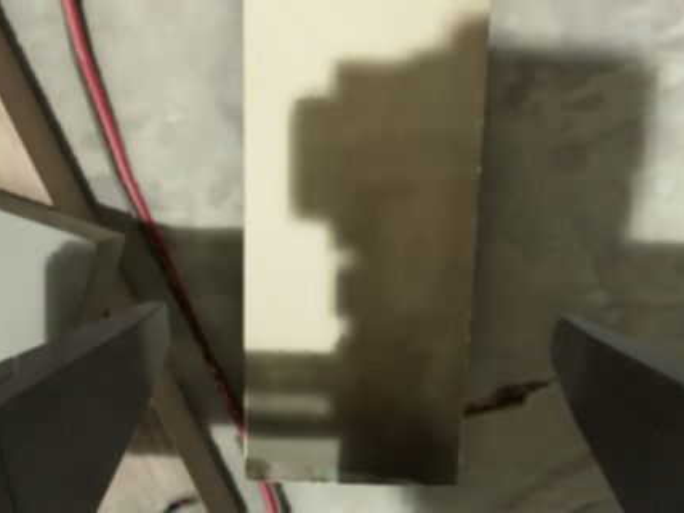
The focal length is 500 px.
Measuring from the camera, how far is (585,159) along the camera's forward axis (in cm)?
16.1

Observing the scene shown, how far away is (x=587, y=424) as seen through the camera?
9.7 cm

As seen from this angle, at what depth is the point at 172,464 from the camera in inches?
5.90

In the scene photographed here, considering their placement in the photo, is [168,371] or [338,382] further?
[168,371]

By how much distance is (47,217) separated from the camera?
128 millimetres

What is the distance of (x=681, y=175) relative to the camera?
6.39 inches

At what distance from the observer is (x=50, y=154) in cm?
14.7

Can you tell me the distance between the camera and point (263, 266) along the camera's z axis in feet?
0.419

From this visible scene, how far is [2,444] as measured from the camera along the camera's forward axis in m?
0.060

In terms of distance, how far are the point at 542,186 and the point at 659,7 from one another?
62 mm

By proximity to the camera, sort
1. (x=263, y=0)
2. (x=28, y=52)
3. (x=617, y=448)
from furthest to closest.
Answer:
(x=28, y=52) > (x=263, y=0) > (x=617, y=448)

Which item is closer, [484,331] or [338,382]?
[338,382]

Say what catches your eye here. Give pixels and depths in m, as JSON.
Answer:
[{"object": "pale rectangular block", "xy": [338, 93], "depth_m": 0.122}, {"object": "red cord", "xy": [160, 255], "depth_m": 0.158}]

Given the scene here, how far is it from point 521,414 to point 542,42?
12.0 centimetres

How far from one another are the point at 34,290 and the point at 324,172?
80 millimetres

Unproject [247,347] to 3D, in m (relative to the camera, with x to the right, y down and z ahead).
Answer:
(-0.025, 0.024, 0.131)

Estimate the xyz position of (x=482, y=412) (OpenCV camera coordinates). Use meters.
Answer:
(0.048, 0.053, 0.172)

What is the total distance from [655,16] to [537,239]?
0.075 metres
